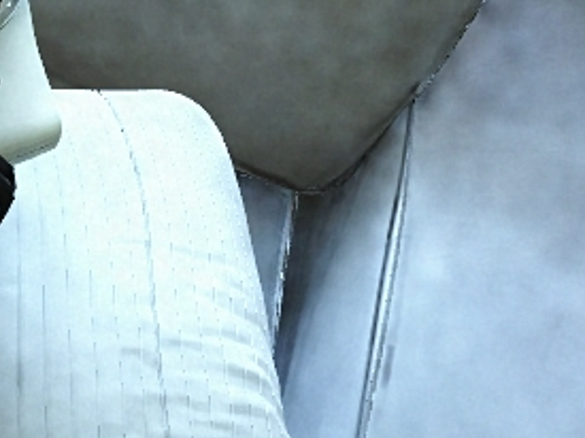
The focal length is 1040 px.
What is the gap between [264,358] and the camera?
23.88 inches

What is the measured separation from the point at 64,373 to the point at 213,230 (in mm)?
154

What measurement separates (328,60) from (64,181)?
28.9 centimetres

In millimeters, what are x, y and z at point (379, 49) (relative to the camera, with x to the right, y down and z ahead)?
(67, -131, 817)

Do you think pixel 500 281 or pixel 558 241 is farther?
pixel 558 241

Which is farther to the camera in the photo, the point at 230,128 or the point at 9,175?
the point at 230,128

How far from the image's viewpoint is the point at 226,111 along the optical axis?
2.756 feet

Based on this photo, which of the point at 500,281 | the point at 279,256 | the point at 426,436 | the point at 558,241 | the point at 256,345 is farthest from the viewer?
the point at 279,256

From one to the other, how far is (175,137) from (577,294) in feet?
1.112

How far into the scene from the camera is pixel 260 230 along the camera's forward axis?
2.929ft

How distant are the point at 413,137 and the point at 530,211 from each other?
10.7 centimetres

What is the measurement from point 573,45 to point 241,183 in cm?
33.3

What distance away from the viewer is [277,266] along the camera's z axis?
2.903 ft

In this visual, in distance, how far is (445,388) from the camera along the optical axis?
0.703m

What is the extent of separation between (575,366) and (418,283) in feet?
0.434

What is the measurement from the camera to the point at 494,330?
2.457 feet

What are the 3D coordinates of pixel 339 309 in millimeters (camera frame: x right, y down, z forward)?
(34, 67, 774)

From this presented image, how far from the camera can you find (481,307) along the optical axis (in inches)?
29.70

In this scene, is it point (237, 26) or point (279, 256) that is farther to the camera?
point (279, 256)

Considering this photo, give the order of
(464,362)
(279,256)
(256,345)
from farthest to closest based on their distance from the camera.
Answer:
1. (279,256)
2. (464,362)
3. (256,345)

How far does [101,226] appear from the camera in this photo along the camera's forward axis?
0.583m

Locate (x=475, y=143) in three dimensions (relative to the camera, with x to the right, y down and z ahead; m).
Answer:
(0.146, -0.061, 0.853)

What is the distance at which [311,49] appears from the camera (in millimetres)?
809
